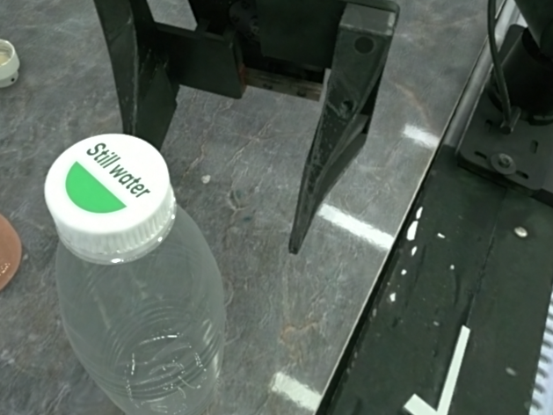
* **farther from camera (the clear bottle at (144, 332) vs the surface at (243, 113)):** the surface at (243, 113)
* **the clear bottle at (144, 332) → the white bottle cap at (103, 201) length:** 5.6 cm
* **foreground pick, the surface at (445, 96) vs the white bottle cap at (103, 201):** the white bottle cap at (103, 201)
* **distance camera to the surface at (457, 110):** 46.4 cm
